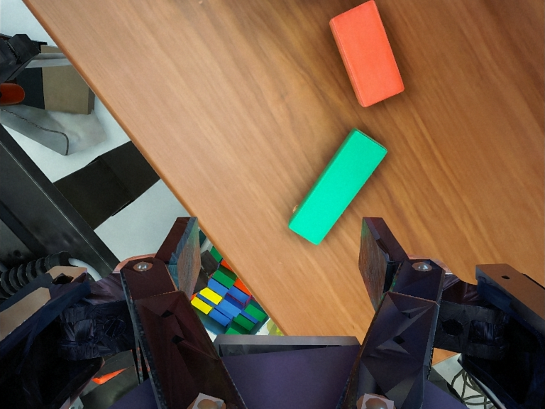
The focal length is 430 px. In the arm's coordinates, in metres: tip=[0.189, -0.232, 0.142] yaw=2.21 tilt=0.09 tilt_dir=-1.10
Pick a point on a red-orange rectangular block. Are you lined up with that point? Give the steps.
Red-orange rectangular block: at (367, 62)
Going straight down, the gripper lands at: (295, 146)
Offset right in the picture ~ 0.046 m
Offset up in the picture ~ 0.062 m
Picture right, in the arm's axes = (cos(yaw), sin(yaw)) = (cos(2.21), sin(2.21)) = (-0.597, 0.803)
Picture up, in the arm's axes = (-sin(yaw), cos(yaw)) = (-0.803, -0.597)
Move = offset right * picture right + offset up * picture up = 0.046 * (-0.597, 0.803) + 0.062 * (-0.803, -0.597) = (-0.077, 0.000) m
Target = tip + move = (0.189, -0.232) + (-0.077, 0.000) = (0.112, -0.232) m
Length of the move = sqrt((-0.077)**2 + 0.000**2) = 0.077 m
Lined up (within 0.02 m)? 0.077 >= 0.02, so no
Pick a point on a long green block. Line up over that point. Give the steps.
Long green block: at (358, 145)
Going straight down, the gripper lands at: (295, 146)
Offset right in the picture ~ 0.045 m
Offset up in the picture ~ 0.005 m
Picture right, in the arm's axes = (cos(yaw), sin(yaw)) = (cos(2.21), sin(2.21)) = (-0.597, 0.803)
Picture up, in the arm's axes = (-sin(yaw), cos(yaw)) = (-0.803, -0.597)
Move = offset right * picture right + offset up * picture up = 0.045 * (-0.597, 0.803) + 0.005 * (-0.803, -0.597) = (-0.031, 0.033) m
Target = tip + move = (0.189, -0.232) + (-0.031, 0.033) = (0.158, -0.199) m
Length of the move = sqrt((-0.031)**2 + 0.033**2) = 0.045 m
Lined up to begin with (within 0.02 m)? 0.045 >= 0.02, so no
